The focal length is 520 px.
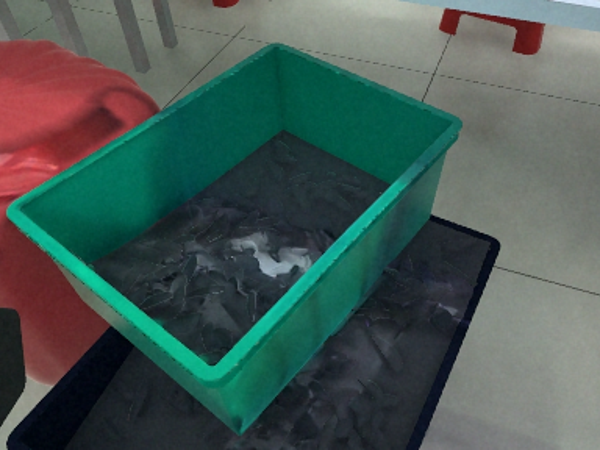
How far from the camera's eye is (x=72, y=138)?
2.679ft

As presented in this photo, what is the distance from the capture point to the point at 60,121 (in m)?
0.841

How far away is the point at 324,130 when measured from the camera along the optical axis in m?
1.029

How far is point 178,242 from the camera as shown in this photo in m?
0.903

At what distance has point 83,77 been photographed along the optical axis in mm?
929

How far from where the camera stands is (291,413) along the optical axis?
80.9 cm

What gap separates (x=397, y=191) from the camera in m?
0.713

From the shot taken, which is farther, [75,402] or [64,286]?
[64,286]

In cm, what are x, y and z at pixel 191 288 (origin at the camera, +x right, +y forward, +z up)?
(-17.5, 84.4, -10.2)

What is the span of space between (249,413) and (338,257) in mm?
254

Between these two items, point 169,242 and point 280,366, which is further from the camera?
point 169,242

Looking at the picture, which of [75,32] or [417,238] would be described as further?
[75,32]

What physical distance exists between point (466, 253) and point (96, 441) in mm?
696

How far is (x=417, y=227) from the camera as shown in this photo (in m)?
0.942

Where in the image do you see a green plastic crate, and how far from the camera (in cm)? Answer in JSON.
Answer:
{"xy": [232, 261], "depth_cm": 87.2}

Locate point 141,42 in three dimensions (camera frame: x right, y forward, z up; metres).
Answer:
(-0.552, 1.833, 0.637)

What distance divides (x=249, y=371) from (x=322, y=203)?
0.411 metres

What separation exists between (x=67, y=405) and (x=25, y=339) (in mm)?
158
